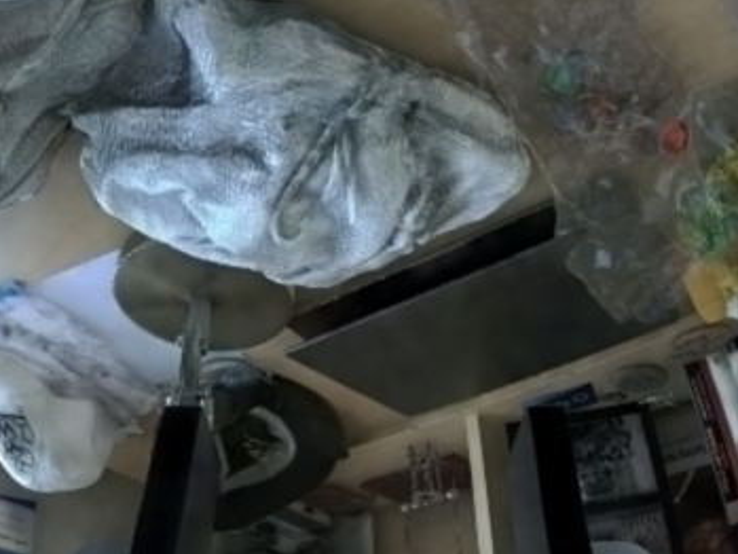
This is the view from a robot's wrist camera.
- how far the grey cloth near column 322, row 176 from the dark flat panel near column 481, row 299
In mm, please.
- Straight line: 238 millimeters.
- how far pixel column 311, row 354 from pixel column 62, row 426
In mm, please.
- Straight line: 354 millimeters.
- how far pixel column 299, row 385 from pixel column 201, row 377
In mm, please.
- Straight line: 118 millimeters.
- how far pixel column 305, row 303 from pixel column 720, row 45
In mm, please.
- Straight line: 440 millimeters.
